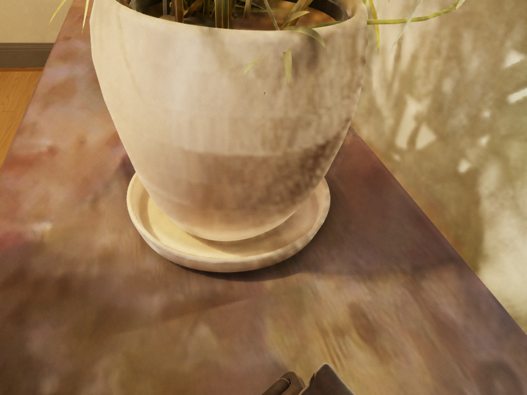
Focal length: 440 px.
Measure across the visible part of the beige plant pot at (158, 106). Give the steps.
Physical span ≈ 14.1 cm
Edge pixels: (112, 120), (351, 120)
Span in the image = 351 - 112 = 239 px
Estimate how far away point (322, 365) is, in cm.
15.9
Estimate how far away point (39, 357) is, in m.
0.239
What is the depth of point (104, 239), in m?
0.317
